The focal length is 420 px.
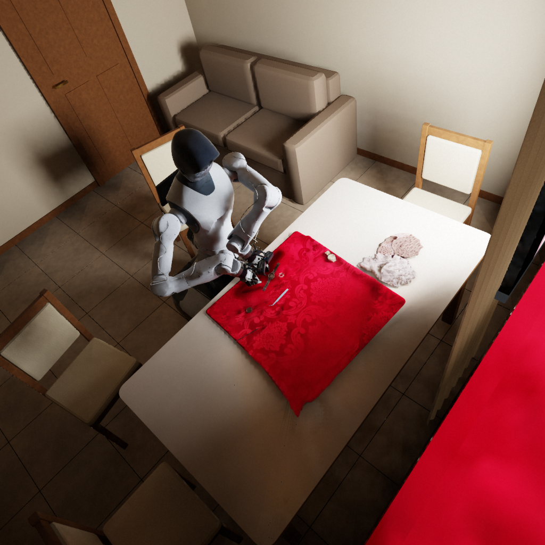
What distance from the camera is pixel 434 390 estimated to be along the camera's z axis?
2.543m

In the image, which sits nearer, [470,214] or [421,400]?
[421,400]

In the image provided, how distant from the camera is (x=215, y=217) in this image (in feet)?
6.715

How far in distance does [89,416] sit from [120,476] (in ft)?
1.683

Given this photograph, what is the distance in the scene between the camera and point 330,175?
12.505 ft

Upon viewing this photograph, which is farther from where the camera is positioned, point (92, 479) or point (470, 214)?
point (470, 214)

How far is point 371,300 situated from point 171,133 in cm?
196.0

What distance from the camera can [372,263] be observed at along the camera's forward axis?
224.2cm

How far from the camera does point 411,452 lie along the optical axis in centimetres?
235.4

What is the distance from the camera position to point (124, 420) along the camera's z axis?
2758 millimetres

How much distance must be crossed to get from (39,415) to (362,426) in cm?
217.9

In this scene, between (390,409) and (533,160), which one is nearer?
(533,160)

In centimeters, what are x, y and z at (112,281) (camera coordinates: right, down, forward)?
(-136.2, 7.9, 356.2)

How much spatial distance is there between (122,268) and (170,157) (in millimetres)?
1092

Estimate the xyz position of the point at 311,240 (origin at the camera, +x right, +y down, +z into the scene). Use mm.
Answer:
(222, -185, 2413)

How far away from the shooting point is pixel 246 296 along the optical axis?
2253 millimetres

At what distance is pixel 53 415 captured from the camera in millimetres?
2867
